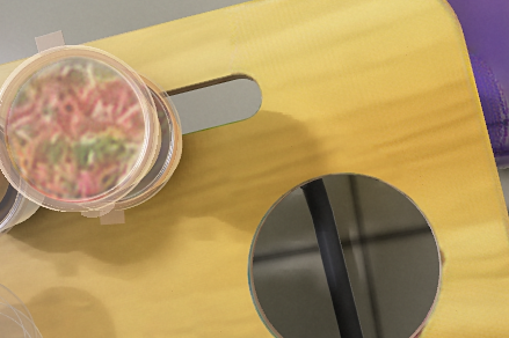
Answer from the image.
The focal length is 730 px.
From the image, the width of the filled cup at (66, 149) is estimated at 55 millimetres.
